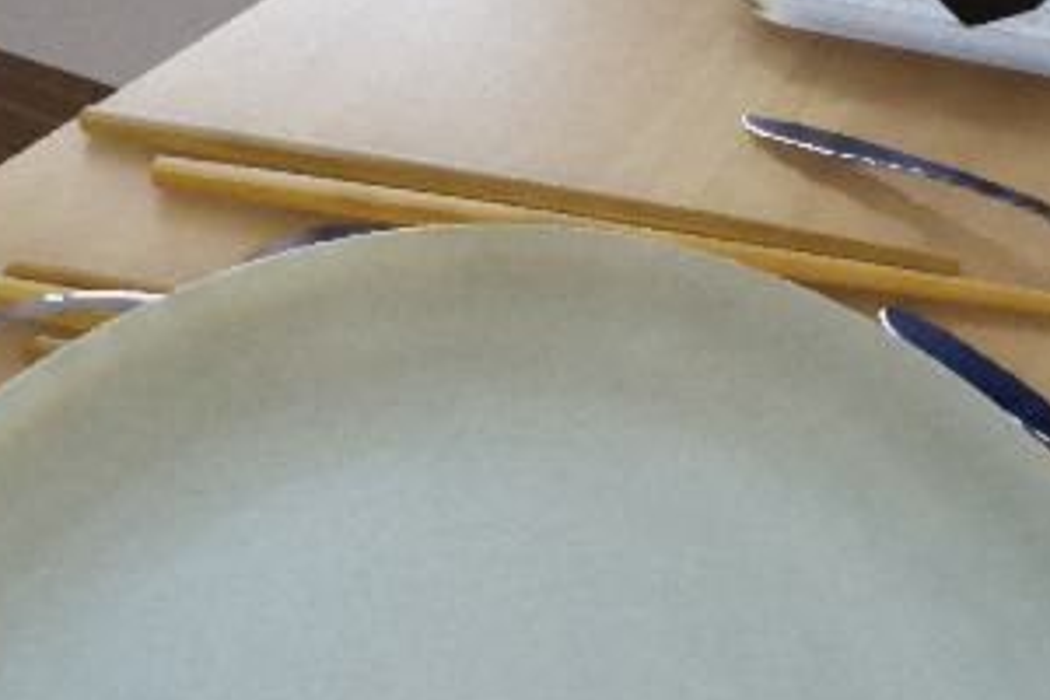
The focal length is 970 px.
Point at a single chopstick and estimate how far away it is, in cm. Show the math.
Position in the image: (292, 148)
Edge pixels: (77, 117), (962, 262)
Apparent size = sqrt((962 - 77)**2 + (262 - 117)**2) = 897 px
Real size ~ 23.6 cm
Distance = focal length * real size / apparent size = 970 * 23.6 / 897 = 25.5 cm
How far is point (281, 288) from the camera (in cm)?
18.0
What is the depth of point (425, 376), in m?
0.179
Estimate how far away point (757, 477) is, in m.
0.160
